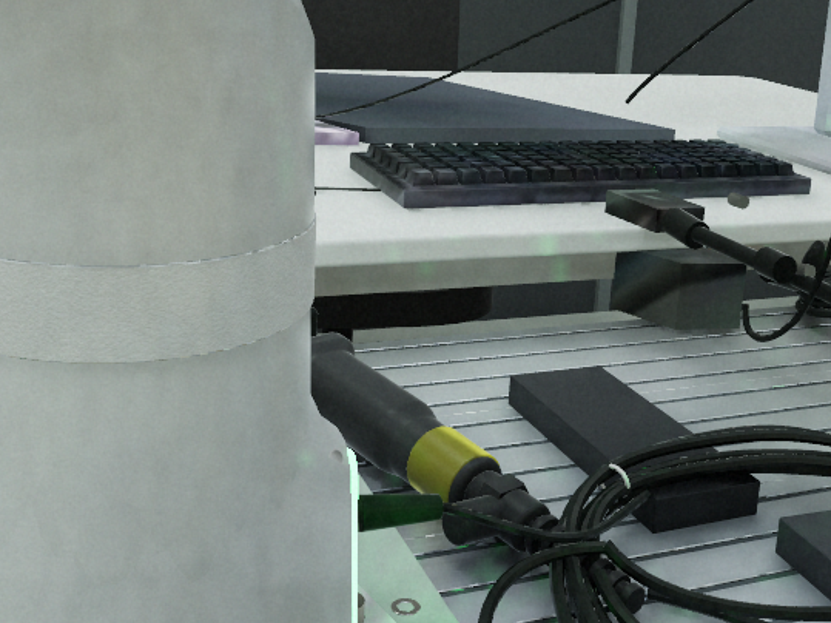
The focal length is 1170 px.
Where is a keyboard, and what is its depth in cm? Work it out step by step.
Location: (619, 168)
Edges: (362, 177), (792, 165)
Apparent span = √((792 - 362)² + (177 - 165)²) = 430 px
Actual span ≈ 35.9 cm
Depth = focal length · actual span / apparent span = 1170 · 35.9 / 430 = 97.7 cm
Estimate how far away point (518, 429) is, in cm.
65.0
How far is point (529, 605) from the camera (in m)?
0.483
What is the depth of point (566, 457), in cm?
62.0
